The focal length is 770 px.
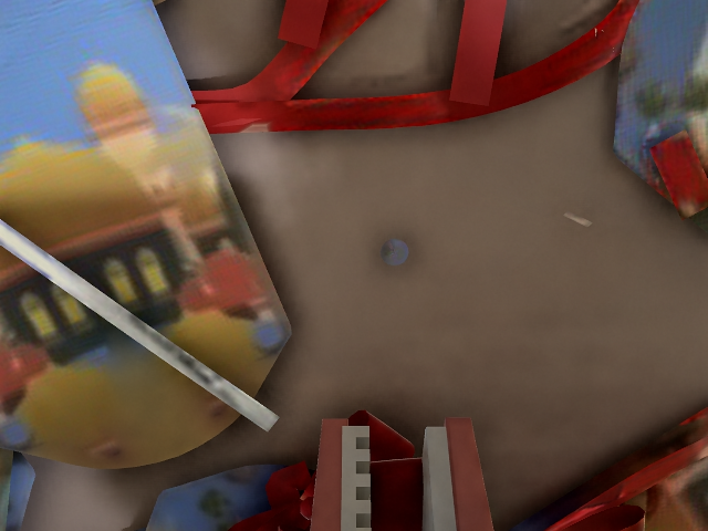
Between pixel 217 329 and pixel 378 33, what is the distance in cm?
5.8

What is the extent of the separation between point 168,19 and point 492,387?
0.087 m

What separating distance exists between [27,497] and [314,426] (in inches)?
2.22

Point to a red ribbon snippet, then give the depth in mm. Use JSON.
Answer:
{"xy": [678, 152], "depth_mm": 127}

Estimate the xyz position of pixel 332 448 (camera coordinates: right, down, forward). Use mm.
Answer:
(-3, 26, 111)

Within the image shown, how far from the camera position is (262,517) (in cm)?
14.5

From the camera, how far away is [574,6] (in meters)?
0.124

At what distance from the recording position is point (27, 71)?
0.121 meters

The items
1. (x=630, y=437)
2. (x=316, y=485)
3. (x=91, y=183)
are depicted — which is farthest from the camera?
(x=630, y=437)

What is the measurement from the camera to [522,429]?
14.9 cm

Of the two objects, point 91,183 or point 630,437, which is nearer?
point 91,183

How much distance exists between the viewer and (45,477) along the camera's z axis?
152 mm

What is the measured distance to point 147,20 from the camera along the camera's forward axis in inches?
4.77

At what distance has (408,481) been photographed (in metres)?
0.119

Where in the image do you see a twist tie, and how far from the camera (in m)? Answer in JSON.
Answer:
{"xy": [219, 384], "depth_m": 0.137}

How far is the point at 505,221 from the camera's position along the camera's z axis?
13.6cm

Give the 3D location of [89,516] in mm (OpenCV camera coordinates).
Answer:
(-53, 51, 155)

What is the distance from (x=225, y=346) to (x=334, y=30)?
0.190 feet

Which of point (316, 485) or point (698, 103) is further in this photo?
point (698, 103)
